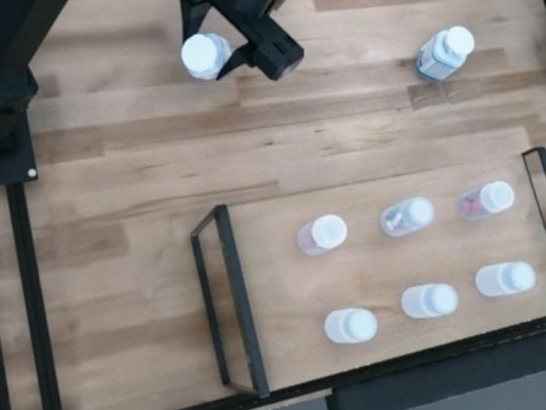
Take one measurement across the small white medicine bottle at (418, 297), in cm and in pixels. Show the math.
Real size ≈ 3.4 cm
Edges: (417, 286), (420, 317)
Size in pixels = √((420 − 417)² + (317 − 286)²) = 31 px
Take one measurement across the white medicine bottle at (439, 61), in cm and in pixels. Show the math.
Real size ≈ 5.5 cm
Edges: (427, 44), (449, 74)
Size in pixels = √((449 − 427)² + (74 − 44)²) = 37 px
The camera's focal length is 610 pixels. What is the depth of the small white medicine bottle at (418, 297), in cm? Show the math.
Distance from the camera = focal length × real size ÷ size in pixels = 610 × 3.4 ÷ 31 = 66.9 cm
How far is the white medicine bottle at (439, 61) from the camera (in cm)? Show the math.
Distance from the camera = focal length × real size ÷ size in pixels = 610 × 5.5 ÷ 37 = 90.7 cm
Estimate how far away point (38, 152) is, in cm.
75.8
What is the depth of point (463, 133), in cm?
90.9
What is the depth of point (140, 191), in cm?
77.8
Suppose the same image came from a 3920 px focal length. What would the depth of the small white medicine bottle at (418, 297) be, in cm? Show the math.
Distance from the camera = focal length × real size ÷ size in pixels = 3920 × 3.4 ÷ 31 = 429.9 cm
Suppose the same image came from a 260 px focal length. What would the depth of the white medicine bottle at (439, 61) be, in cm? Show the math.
Distance from the camera = focal length × real size ÷ size in pixels = 260 × 5.5 ÷ 37 = 38.6 cm
